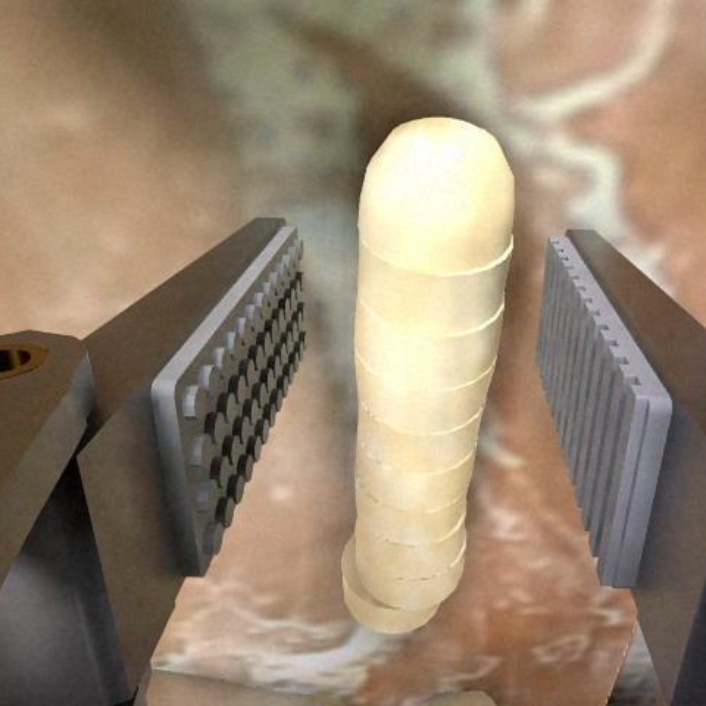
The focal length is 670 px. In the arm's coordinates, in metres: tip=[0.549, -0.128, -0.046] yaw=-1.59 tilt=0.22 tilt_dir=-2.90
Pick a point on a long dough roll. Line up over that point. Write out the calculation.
Long dough roll: at (374, 584)
Going straight down, the gripper lands at: (421, 247)
Offset right in the picture ~ -0.010 m
Offset up in the picture ~ -0.073 m
Picture right, in the arm's axes = (cos(yaw), sin(yaw)) = (cos(-1.59), sin(-1.59)) = (-0.019, -1.000)
Picture up, in the arm's axes = (-sin(yaw), cos(yaw)) = (1.000, -0.019)
Move = offset right * picture right + offset up * picture up = -0.010 * (-0.019, -1.000) + (-0.073) * (1.000, -0.019) = (-0.073, 0.011) m
Target = tip + move = (0.549, -0.128) + (-0.073, 0.011) = (0.476, -0.117) m
Distance to move = sqrt((-0.073)**2 + 0.011**2) = 0.074 m
Already lined up (within 0.02 m)? 0.074 >= 0.02, so no
